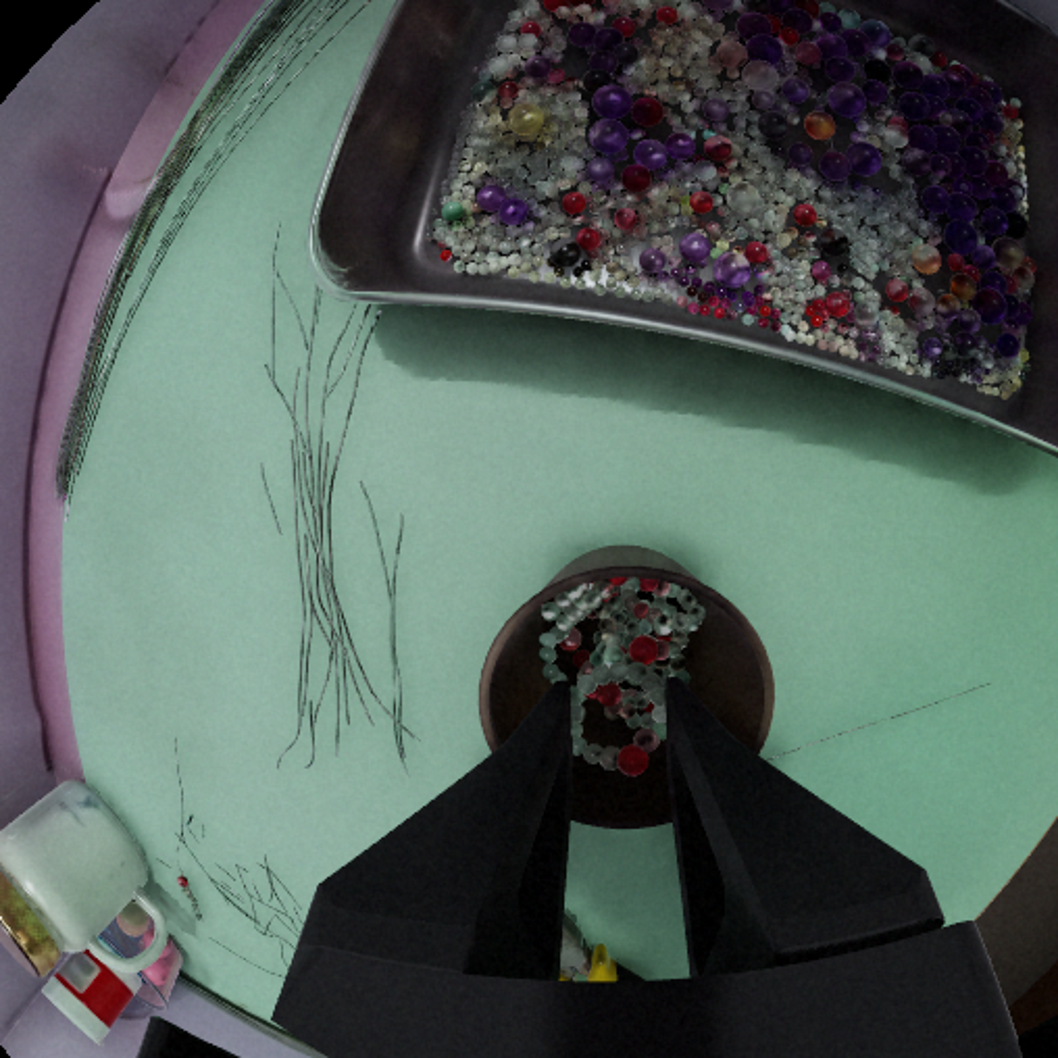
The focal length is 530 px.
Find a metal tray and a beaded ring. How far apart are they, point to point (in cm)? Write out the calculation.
Metal tray: pixel (398, 163), depth ≈ 12.5 cm
Beaded ring: pixel (630, 754), depth ≈ 11.2 cm
Offset across the image ≈ 18.8 cm
Depth offset = 12.5 − 11.2 = 1.3 cm
Straight-line distance = √(offset across the image² + depth offset²) = √(18.8² + 1.3²) = 18.8 cm
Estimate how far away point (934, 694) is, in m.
0.181
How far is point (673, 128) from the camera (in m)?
0.131
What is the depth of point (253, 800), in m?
0.200
